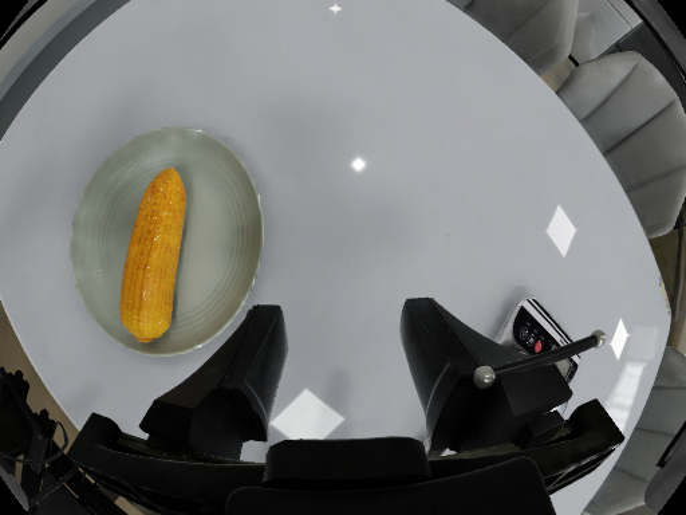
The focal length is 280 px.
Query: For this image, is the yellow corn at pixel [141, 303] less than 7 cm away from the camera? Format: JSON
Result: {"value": false}
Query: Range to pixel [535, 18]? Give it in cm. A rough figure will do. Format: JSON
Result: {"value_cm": 35}
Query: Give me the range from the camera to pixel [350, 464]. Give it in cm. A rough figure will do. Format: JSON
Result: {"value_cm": 3}
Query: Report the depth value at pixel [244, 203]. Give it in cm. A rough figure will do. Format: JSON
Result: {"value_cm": 21}
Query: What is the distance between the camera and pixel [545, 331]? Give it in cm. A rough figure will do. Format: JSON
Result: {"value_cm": 23}
